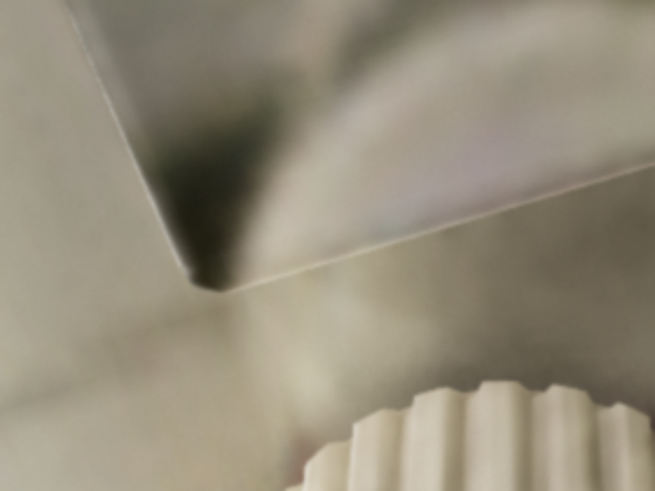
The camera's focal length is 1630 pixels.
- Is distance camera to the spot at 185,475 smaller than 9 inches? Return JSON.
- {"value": true}
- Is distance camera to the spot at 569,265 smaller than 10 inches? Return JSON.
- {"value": true}
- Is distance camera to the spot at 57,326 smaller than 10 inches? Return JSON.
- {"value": true}
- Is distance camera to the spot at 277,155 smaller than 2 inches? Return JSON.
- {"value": false}
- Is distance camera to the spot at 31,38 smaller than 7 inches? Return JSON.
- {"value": true}
